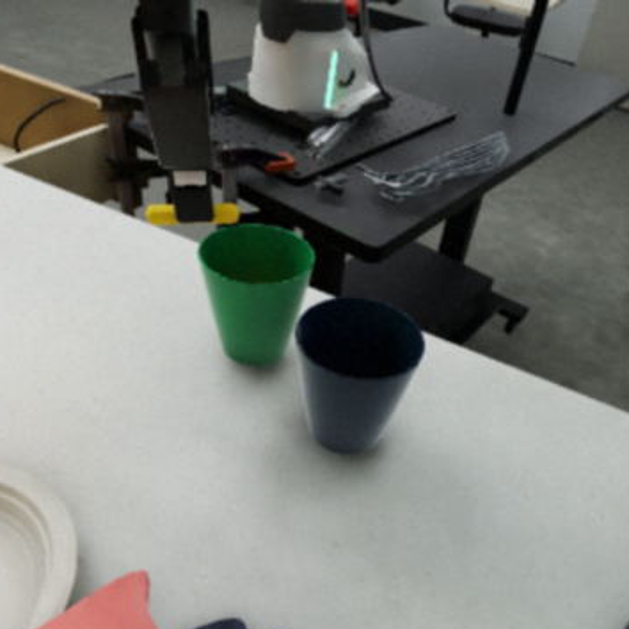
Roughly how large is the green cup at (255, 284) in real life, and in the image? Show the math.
True size ≈ 10.5 cm
Edge pixels: (255, 223), (255, 365)
Size in the image = 365 − 223 = 142 px
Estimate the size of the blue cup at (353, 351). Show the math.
True size ≈ 9.9 cm
Edge pixels: (312, 435), (379, 300)
Size in the image = √((379 − 312)² + (435 − 300)²) = 151 px
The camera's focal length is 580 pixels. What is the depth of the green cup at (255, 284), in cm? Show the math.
Distance = focal length × true size / size in the image = 580 × 10.5 / 142 = 42.9 cm
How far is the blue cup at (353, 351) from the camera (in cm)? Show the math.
Distance = focal length × true size / size in the image = 580 × 9.9 / 151 = 38.0 cm
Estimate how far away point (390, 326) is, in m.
0.385
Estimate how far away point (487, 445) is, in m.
0.413
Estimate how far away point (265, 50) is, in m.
0.812
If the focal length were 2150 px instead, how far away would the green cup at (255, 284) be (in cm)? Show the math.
Distance = focal length × true size / size in the image = 2150 × 10.5 / 142 = 159.0 cm
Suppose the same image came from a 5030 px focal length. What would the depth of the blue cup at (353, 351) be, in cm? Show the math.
Distance = focal length × true size / size in the image = 5030 × 9.9 / 151 = 329.8 cm
